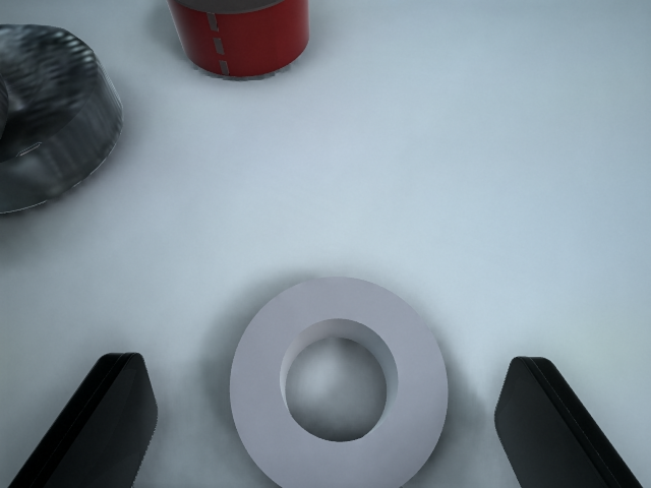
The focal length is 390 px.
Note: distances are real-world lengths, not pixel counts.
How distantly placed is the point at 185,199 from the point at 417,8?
0.137 metres

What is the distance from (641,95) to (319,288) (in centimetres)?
15.4

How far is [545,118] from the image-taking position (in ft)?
0.478

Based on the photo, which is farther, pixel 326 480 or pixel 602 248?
pixel 602 248

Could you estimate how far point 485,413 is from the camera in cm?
9.7

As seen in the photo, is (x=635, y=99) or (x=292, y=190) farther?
(x=635, y=99)

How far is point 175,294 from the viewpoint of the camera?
0.362ft

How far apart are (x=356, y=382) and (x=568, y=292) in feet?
0.218

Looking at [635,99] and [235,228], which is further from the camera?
[635,99]

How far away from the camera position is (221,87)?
0.151 metres

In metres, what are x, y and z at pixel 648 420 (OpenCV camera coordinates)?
(0.079, 0.043, 0.097)

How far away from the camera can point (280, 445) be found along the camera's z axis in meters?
0.077

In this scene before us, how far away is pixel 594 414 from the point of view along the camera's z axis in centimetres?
9.7

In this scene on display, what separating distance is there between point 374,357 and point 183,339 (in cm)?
5.1

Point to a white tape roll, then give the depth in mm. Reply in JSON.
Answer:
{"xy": [282, 445], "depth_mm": 77}

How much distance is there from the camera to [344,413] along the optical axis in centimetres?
9.6

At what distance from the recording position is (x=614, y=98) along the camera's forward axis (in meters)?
0.152

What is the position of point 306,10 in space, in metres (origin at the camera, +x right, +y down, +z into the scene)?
(-0.007, -0.088, 0.148)
